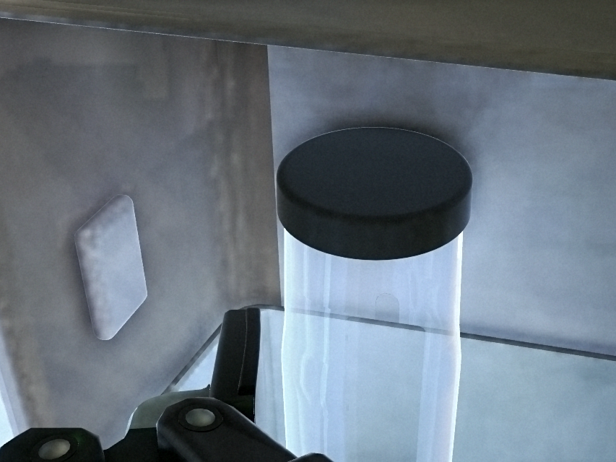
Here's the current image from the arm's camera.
Measured in 3D, the distance from the spot at pixel column 539, row 145 to the spot at pixel column 547, row 85 is 0.018 meters.
The Euclidean distance from the spot at pixel column 159, row 217 to the spot at pixel column 178, row 289 measures 0.029 meters.
The camera is separated from the spot at pixel column 539, row 145 by 0.239 meters.
The spot at pixel column 513, row 428 lies at roughly 0.292 meters from the camera.
Depth-wise, of the spot at pixel column 573, row 37 and the spot at pixel column 547, row 85, the nearer is the spot at pixel column 573, row 37.
The spot at pixel column 159, row 217 has a depth from the camera of 0.245 meters.
The distance from the camera to the spot at pixel column 42, row 398 is 0.211 meters.
The spot at pixel column 178, row 289 appears at a camera distance of 0.264 meters.
